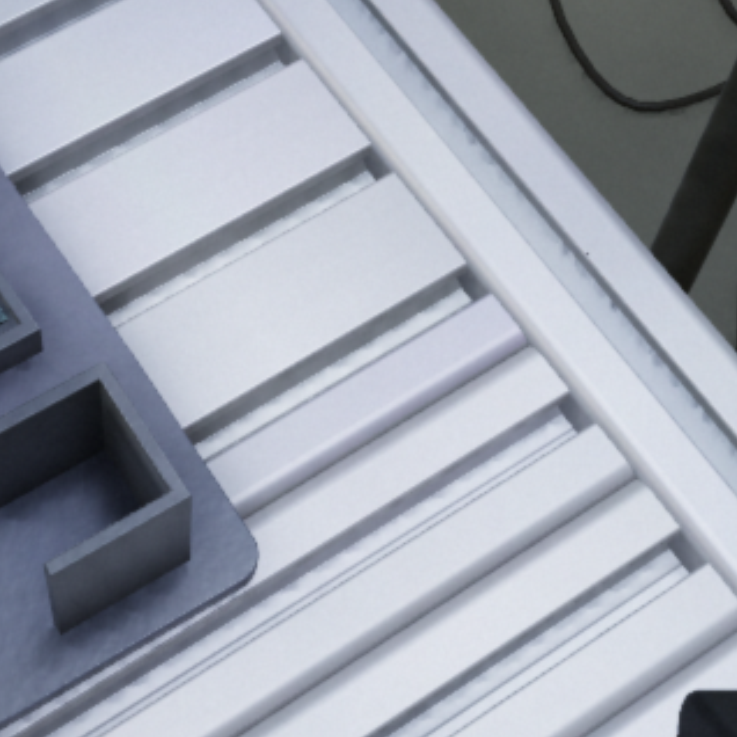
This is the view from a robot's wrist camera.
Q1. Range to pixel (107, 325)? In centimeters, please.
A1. 42.5cm

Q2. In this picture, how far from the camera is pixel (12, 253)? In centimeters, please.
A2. 43.1cm

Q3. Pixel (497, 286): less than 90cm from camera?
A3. Yes

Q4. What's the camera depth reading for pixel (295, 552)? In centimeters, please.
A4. 41.2cm

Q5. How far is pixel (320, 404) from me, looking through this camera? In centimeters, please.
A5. 42.8cm

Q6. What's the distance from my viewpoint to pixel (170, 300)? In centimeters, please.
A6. 43.6cm

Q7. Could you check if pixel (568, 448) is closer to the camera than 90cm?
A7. Yes

